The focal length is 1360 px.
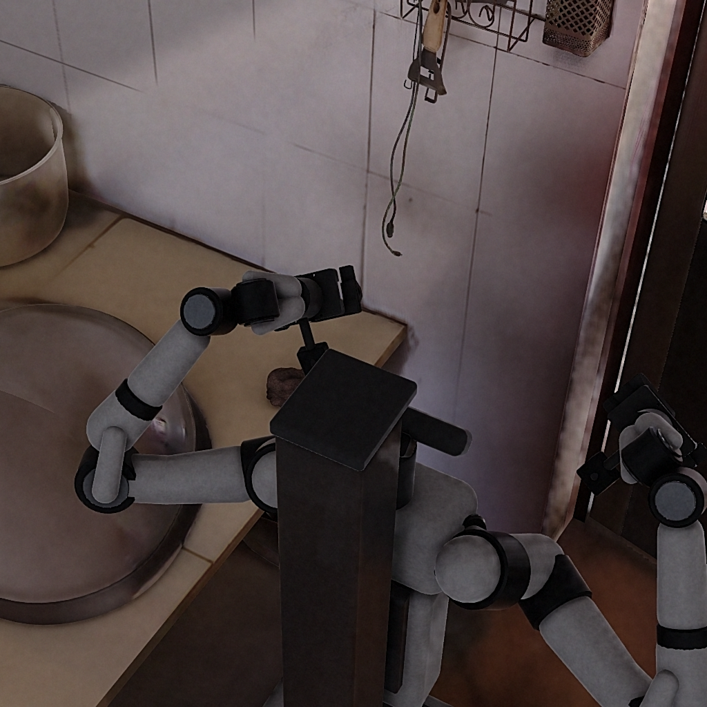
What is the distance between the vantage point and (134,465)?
6.122 ft

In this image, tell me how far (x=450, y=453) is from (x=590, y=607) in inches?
12.17

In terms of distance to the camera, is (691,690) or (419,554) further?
(419,554)

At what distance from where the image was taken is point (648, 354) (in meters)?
2.462

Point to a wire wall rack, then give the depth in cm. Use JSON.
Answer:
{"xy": [514, 1], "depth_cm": 177.9}

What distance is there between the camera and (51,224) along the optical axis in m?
2.516

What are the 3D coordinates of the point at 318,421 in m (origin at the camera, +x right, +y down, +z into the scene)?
(-0.036, 0.069, 1.389)

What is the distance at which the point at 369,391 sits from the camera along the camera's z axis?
4.661 feet

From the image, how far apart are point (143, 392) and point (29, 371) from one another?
443 millimetres

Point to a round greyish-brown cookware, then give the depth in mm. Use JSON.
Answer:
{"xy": [178, 530], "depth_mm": 2071}

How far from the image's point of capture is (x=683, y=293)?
7.636 feet

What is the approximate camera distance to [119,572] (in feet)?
6.534

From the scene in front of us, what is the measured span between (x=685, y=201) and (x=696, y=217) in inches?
1.21

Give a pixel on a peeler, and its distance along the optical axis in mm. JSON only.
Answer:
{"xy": [432, 38], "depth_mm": 1838}

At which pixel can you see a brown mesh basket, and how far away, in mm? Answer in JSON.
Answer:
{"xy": [557, 45], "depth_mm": 1835}

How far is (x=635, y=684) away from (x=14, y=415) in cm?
103.3

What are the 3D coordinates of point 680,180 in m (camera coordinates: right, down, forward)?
(0.528, -0.279, 2.200)

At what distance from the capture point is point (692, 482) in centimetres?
155.4

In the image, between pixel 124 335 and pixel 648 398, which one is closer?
pixel 648 398

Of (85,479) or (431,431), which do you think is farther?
(85,479)

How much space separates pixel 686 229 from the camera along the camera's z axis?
224.5 cm
